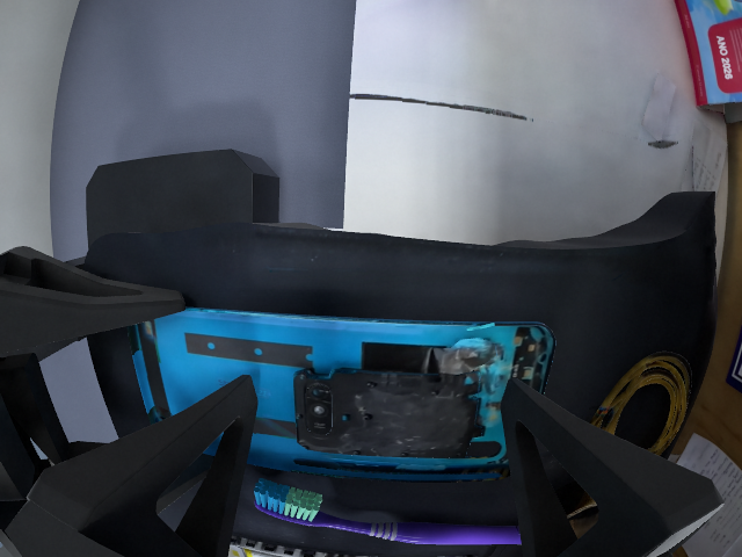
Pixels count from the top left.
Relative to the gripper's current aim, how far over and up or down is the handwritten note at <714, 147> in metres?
Right: 0.367 m, then up: 0.120 m.
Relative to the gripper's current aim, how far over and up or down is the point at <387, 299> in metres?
Right: 0.002 m, then up: 0.028 m.
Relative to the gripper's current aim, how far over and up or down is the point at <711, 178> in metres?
Right: 0.358 m, then up: 0.085 m.
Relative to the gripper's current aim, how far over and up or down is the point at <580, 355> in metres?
Right: 0.078 m, then up: 0.007 m.
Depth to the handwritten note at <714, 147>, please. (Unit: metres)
0.209 m.
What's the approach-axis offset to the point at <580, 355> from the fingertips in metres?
0.009 m.
